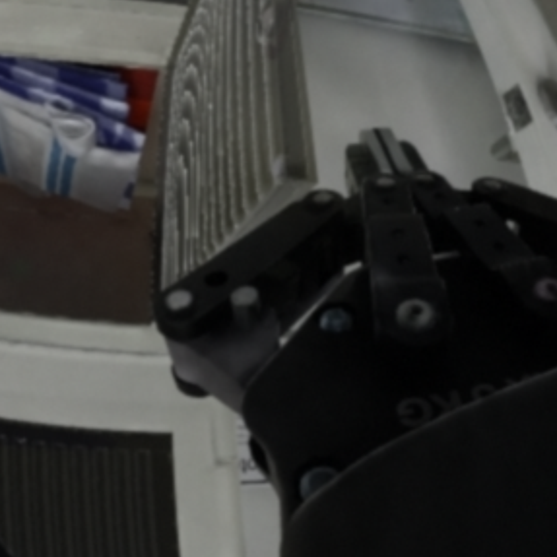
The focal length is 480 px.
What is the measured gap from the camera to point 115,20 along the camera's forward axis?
32.3 centimetres

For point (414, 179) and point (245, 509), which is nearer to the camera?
point (414, 179)

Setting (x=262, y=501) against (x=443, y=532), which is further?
(x=262, y=501)

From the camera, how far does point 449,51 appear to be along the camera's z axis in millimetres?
918

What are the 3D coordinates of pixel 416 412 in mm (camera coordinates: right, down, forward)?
(21, 22, 71)

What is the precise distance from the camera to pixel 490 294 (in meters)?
0.088

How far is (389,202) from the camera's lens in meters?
0.117

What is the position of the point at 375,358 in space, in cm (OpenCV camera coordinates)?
(1.6, 1.4, 8.1)

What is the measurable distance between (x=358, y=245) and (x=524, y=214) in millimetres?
44

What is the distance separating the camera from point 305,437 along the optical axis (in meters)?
0.070

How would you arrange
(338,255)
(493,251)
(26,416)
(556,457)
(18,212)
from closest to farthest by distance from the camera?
(556,457)
(493,251)
(338,255)
(26,416)
(18,212)

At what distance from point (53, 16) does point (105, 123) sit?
9.9 cm

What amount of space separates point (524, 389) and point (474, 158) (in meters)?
0.893

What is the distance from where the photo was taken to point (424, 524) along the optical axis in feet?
0.132

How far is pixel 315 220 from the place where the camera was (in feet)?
0.368

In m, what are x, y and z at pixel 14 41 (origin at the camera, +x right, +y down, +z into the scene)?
(-0.208, -0.167, 0.294)

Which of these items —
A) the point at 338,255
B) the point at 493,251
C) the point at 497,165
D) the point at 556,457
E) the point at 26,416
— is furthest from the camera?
the point at 497,165

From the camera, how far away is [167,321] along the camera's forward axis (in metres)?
0.089

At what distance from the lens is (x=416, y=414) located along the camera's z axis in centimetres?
7.1

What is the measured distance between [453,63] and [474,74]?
2.30 inches

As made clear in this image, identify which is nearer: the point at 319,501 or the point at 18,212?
the point at 319,501

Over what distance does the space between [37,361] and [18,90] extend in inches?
9.20

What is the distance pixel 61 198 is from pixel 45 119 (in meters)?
0.218
